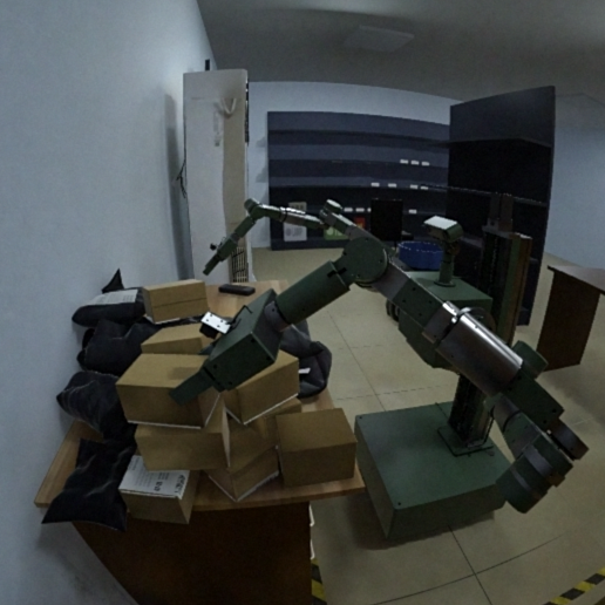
| depth at the point at column 299, row 417 | 56.6 centimetres. |
| the black mailer near column 102, row 481 z-depth | 47.7 centimetres. |
| depth of the point at column 120, row 334 | 73.6 centimetres. |
| far object the brown box near column 144, row 385 vs the point at column 464, row 599 | The point at column 464, row 599. |
| the point at column 332, row 394 distance to camera | 201.4 centimetres. |
| the point at column 201, row 108 camera range | 162.0 centimetres. |
| the point at column 258, row 209 depth value | 127.9 centimetres. |
